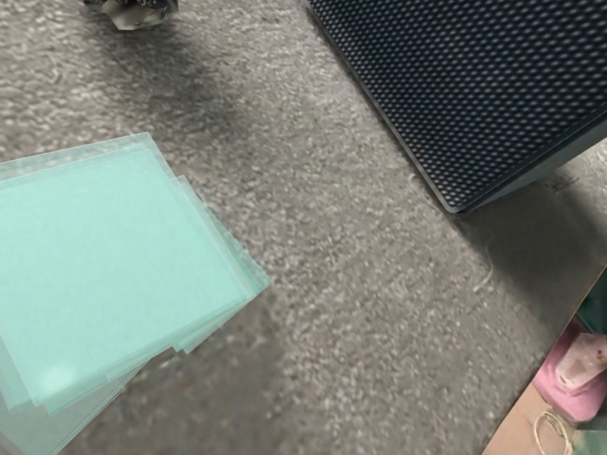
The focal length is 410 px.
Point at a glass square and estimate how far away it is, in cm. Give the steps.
Pixel: (136, 244)
Edges: (43, 154), (142, 352)
Span in pixels = √((142 − 43)² + (352 − 154)²) = 221 px
Physical span ≈ 7.1 cm
Distance = focal length × physical span / span in pixels = 410 × 7.1 / 221 = 13.2 cm
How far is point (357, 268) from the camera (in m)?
0.246
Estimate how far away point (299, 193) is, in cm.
25.3
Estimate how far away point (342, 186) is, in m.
0.272
